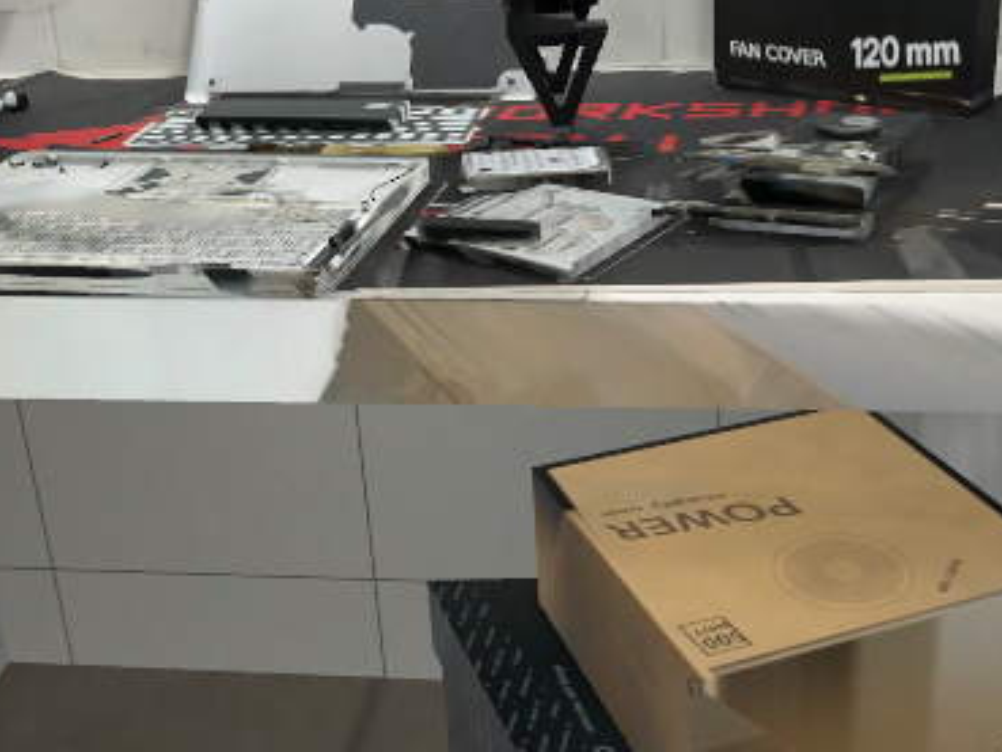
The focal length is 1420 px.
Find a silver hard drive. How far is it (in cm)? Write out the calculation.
Position in the image: (481, 169)
Edges: (462, 172), (610, 165)
Apparent size = √((610 − 462)² + (172 − 165)²) = 148 px
True size ≈ 10.8 cm
Depth = focal length × true size / apparent size = 1420 × 10.8 / 148 = 103.6 cm
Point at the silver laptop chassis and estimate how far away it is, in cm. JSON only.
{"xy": [156, 234], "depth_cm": 92.3}
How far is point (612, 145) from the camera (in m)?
1.09
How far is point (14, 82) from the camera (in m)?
1.42
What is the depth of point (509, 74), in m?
1.27
